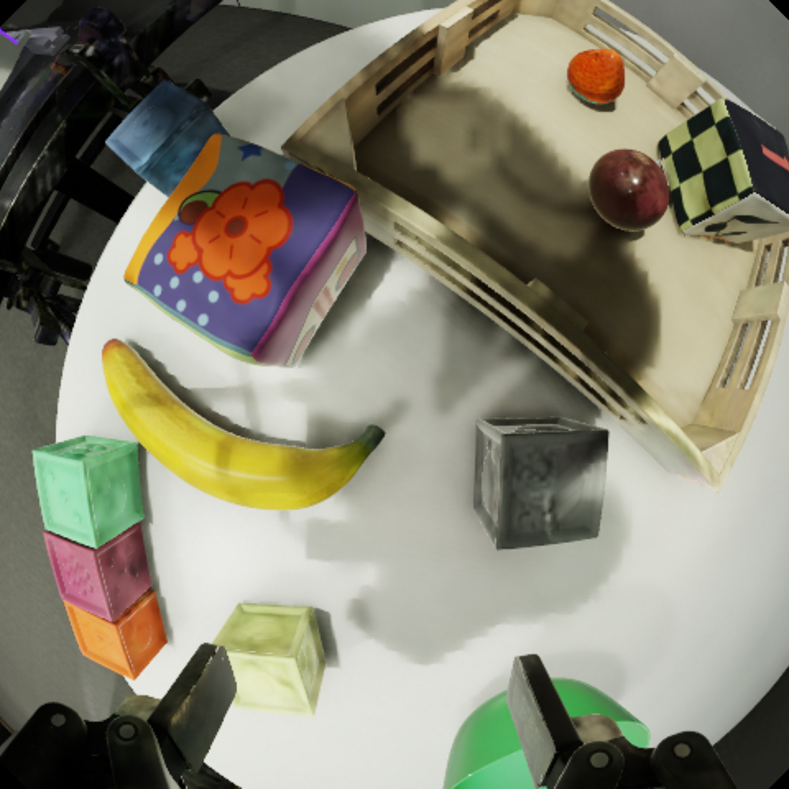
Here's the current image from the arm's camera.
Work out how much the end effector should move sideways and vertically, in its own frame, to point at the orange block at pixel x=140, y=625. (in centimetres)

17.3 left and 8.5 down

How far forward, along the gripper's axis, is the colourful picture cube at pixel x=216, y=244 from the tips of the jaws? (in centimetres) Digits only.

3.0

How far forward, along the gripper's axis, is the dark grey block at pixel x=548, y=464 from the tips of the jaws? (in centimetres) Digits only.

5.7

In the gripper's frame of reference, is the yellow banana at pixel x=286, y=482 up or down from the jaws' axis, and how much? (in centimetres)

3.7 up

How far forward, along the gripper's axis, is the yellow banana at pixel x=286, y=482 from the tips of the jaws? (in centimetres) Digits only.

7.4

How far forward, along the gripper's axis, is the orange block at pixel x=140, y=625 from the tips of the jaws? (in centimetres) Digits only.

8.1

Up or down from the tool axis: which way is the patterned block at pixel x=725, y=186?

up

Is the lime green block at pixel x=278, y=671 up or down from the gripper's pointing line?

down

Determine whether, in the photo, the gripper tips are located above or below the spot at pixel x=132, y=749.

above

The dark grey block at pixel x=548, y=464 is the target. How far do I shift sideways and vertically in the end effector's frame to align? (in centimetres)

7.5 right and 5.0 up

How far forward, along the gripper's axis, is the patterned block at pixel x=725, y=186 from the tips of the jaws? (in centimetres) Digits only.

4.7

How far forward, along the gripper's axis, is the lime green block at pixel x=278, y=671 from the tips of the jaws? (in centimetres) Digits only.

5.7

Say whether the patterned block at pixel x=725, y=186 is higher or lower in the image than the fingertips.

higher

